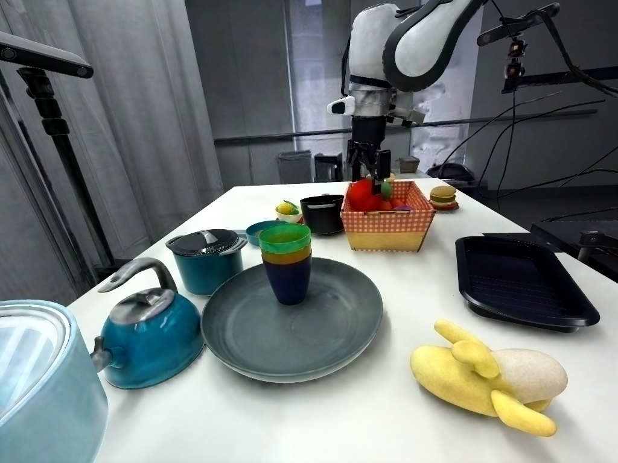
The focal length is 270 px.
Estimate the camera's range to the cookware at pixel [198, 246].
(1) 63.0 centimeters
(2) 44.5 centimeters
2
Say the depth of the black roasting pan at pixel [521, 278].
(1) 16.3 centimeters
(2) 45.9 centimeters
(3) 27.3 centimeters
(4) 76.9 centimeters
2
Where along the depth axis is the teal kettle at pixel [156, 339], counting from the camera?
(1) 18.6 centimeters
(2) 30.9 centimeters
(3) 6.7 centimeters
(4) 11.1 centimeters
2
